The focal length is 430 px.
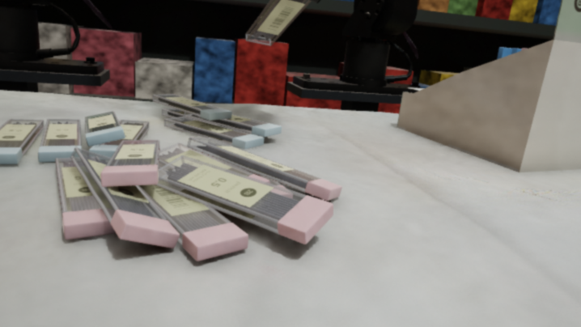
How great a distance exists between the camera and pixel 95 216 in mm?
139

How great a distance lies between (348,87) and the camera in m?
0.597

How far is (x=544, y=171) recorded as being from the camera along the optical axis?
275 millimetres

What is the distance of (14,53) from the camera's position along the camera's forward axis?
1.592 ft

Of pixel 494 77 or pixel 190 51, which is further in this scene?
pixel 190 51

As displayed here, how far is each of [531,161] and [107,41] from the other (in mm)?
1091

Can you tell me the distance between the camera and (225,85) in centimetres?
118.4

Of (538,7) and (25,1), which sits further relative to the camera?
(538,7)

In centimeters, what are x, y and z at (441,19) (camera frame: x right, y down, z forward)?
(42.6, -40.8, 121.1)

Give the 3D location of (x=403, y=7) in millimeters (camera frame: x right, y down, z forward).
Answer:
(150, -207, 570)

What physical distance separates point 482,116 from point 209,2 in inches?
44.67

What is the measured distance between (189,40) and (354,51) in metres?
0.823

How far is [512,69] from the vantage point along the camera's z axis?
26.7 cm

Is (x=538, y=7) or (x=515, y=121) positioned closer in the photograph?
(x=515, y=121)

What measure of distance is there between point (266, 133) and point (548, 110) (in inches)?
6.74

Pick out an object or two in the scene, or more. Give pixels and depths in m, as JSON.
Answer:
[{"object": "pale capped clear case", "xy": [264, 128], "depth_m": 0.269}, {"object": "pink capped clear case", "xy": [135, 216], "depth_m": 0.131}]

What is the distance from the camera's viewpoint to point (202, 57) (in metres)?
1.152

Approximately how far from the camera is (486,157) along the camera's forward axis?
287 mm
